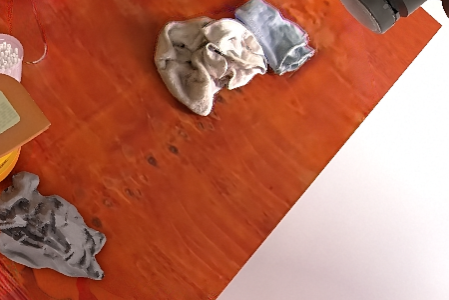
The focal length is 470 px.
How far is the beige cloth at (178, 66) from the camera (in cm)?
74.1
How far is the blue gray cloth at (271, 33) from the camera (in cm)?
83.9
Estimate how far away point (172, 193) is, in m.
0.667
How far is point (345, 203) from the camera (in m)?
1.625
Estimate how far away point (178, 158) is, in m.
0.694
